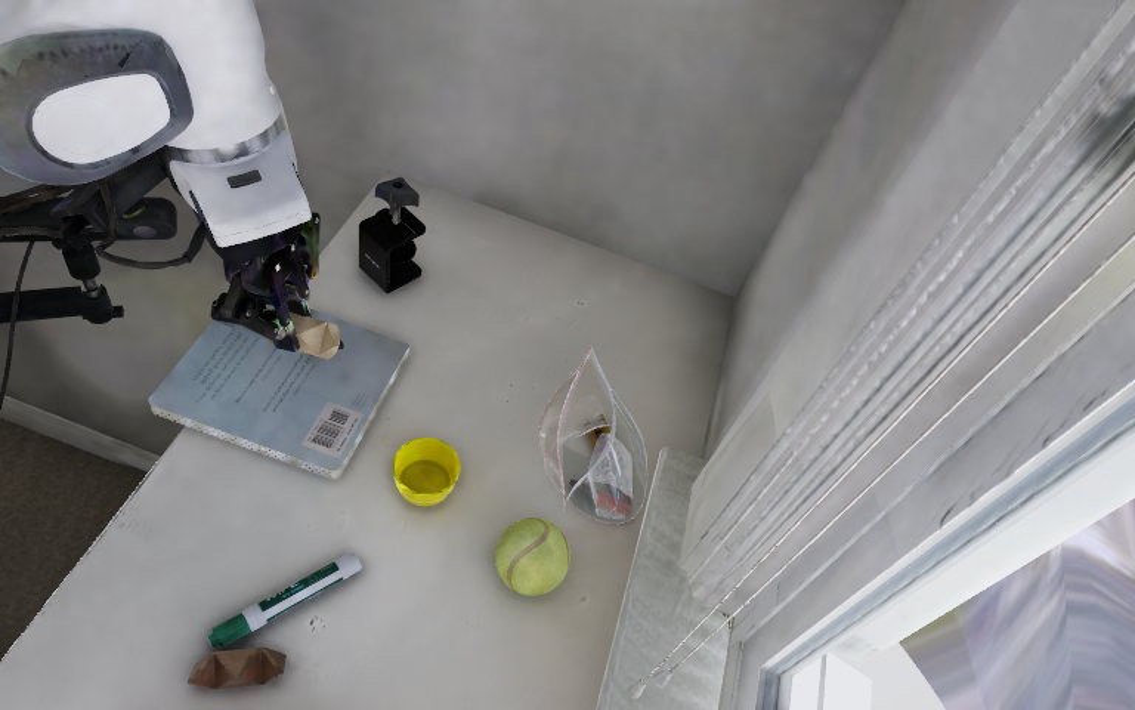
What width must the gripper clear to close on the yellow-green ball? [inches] 2.4 inches
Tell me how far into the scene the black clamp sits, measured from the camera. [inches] 31.4 inches
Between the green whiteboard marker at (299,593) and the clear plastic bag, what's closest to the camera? the green whiteboard marker
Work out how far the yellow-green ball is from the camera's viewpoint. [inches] 24.6 inches
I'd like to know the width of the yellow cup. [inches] 2.3 inches
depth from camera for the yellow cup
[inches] 27.6 inches
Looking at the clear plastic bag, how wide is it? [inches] 3.7 inches
